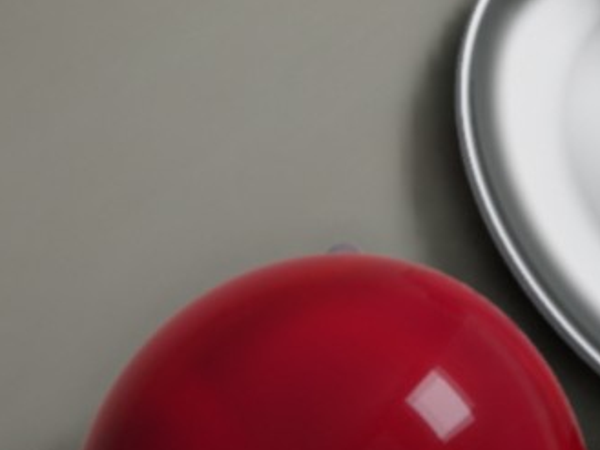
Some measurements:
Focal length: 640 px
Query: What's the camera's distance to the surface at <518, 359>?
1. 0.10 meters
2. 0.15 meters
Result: 1
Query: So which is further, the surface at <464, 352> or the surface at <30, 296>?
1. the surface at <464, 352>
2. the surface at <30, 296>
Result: 2
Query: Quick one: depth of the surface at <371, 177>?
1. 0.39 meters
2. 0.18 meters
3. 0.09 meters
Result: 2
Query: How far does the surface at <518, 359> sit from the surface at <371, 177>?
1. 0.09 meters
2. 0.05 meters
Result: 1
